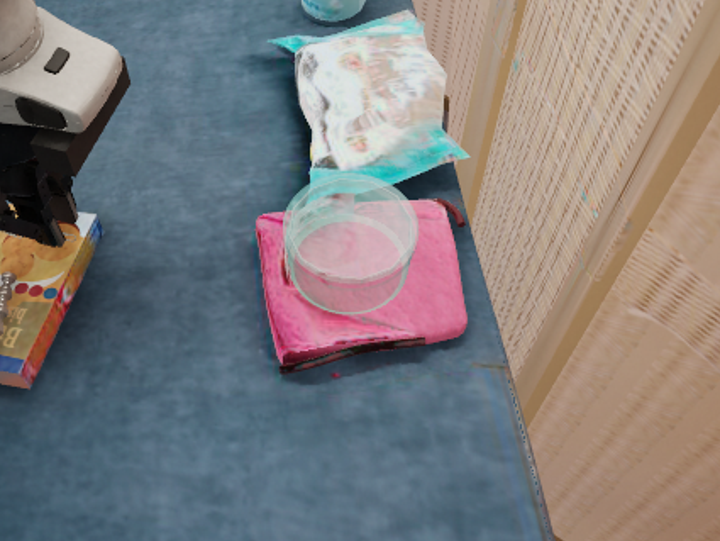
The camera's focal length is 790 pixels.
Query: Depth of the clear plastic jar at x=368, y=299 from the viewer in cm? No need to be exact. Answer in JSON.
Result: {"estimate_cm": 62}
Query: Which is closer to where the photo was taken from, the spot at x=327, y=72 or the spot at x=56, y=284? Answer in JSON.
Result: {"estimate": "spot at x=56, y=284"}
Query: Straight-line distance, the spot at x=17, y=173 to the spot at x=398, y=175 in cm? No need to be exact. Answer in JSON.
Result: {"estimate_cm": 33}
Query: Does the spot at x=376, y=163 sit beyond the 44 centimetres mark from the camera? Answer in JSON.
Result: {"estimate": true}
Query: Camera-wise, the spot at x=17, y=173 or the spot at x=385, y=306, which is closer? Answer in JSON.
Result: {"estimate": "spot at x=17, y=173"}
